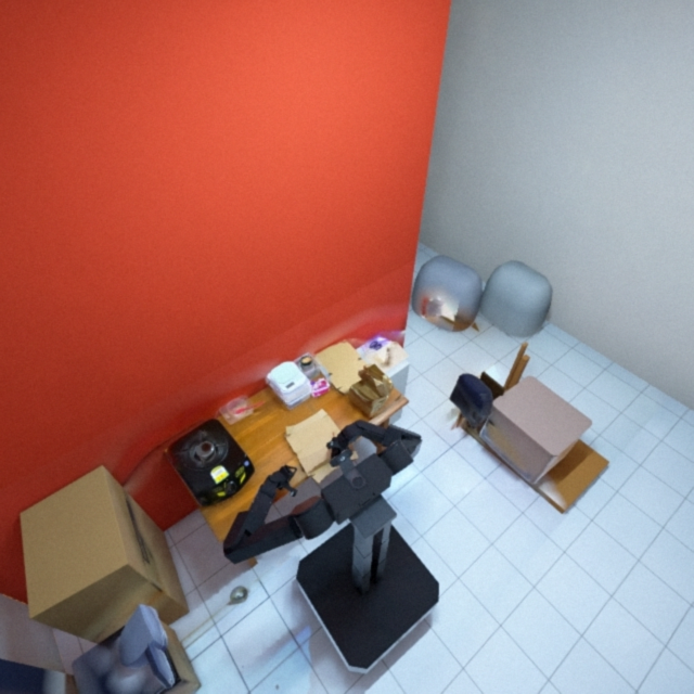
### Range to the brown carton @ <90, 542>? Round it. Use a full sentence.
Seen from the camera, the brown carton @ <90, 542> lies at a depth of 1.8 m.

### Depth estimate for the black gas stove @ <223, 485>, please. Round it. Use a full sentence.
The distance between the camera and the black gas stove @ <223, 485> comes out to 2.1 m.

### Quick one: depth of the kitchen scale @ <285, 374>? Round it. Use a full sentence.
The kitchen scale @ <285, 374> sits 2.4 m from the camera.

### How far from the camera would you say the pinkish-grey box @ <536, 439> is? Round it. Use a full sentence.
The pinkish-grey box @ <536, 439> appears at a camera distance of 2.6 m.

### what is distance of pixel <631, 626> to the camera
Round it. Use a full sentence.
Pixel <631, 626> has a depth from the camera of 2.4 m.

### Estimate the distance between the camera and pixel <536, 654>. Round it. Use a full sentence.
Pixel <536, 654> sits 2.3 m from the camera.

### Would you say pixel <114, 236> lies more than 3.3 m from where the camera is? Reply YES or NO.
NO

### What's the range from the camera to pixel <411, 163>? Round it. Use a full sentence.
The image puts pixel <411, 163> at a depth of 2.3 m.

